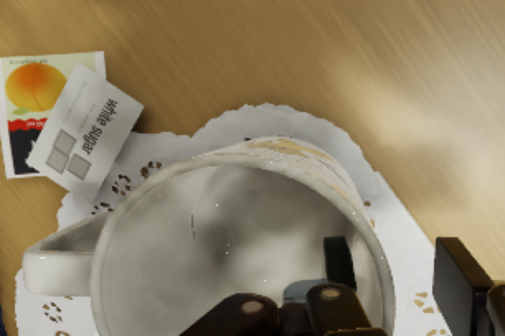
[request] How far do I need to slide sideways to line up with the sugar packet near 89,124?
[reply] Left by 127 millimeters.
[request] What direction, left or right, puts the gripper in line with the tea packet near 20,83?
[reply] Left.
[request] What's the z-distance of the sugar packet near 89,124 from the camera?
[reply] 235 millimeters.
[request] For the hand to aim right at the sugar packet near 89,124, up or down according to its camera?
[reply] Up.
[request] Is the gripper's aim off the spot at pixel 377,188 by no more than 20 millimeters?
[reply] Yes.
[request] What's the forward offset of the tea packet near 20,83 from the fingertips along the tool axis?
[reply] 85 millimeters.
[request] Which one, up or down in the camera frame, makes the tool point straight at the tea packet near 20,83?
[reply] Up.
